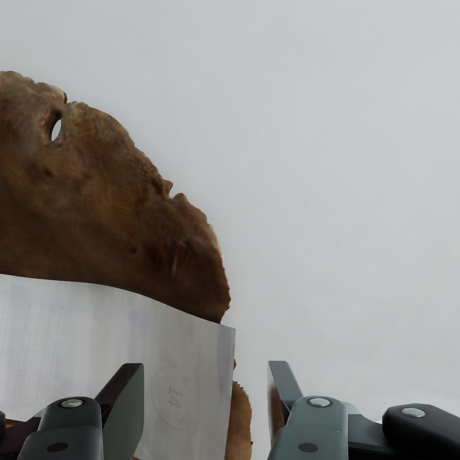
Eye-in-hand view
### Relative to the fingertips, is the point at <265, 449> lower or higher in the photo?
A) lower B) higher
A) lower

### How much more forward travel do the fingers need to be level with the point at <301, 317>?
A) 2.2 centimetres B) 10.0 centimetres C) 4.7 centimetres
B) 10.0 centimetres

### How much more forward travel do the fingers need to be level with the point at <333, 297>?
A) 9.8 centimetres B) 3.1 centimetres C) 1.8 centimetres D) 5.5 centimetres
A) 9.8 centimetres

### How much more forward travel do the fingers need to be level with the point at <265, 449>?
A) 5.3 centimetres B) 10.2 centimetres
B) 10.2 centimetres

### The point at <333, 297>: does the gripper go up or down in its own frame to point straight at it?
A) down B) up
B) up

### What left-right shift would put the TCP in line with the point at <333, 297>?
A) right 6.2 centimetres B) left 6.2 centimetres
A) right 6.2 centimetres

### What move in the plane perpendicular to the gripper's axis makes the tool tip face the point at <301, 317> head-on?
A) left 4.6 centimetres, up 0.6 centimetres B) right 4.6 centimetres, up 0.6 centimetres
B) right 4.6 centimetres, up 0.6 centimetres

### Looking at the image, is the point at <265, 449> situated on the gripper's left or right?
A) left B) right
B) right

